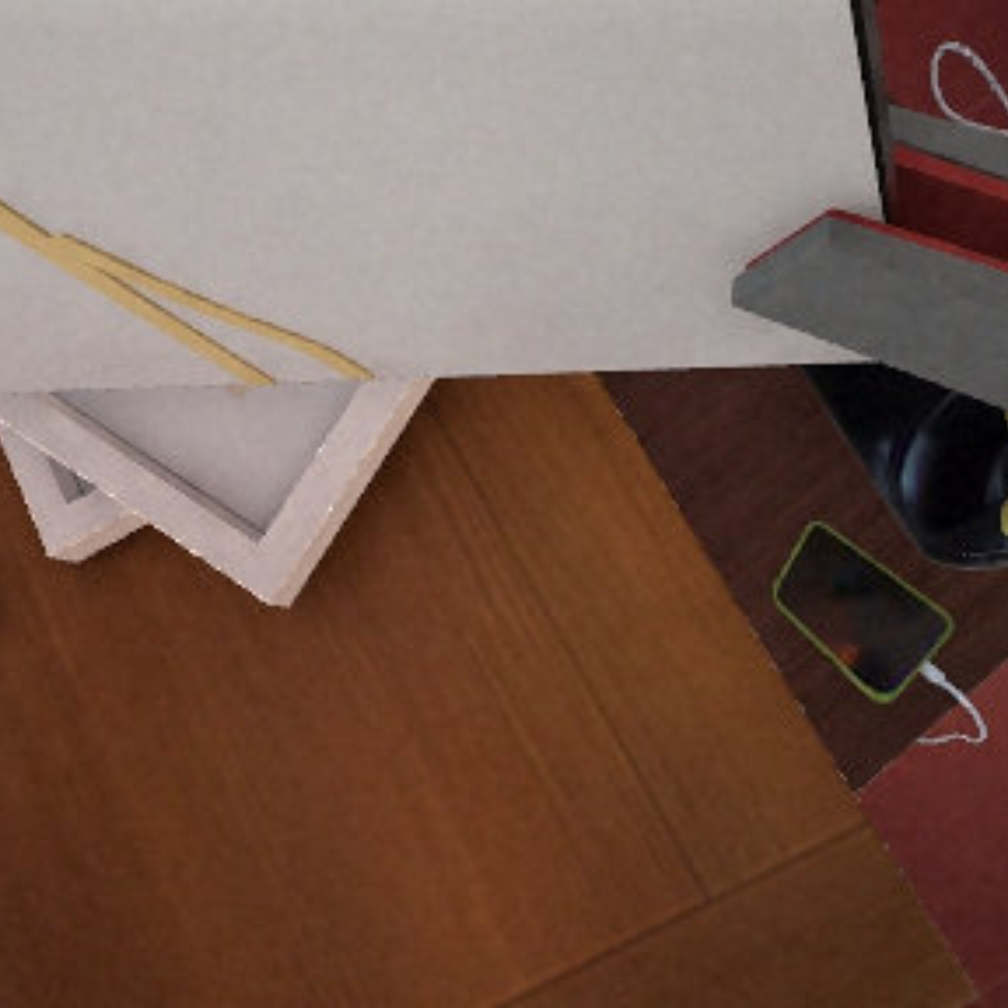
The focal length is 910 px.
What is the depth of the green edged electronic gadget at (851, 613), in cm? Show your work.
Actual span ≈ 7.1 cm
Opposite edges: (819, 650), (888, 571)
Span in the image = √((888 - 819)² + (650 - 571)²) = 105 px
Depth = focal length × actual span / span in the image = 910 × 7.1 / 105 = 61.5 cm
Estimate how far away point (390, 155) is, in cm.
13.8
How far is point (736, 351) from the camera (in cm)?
18.3
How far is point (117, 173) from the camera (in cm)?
15.9
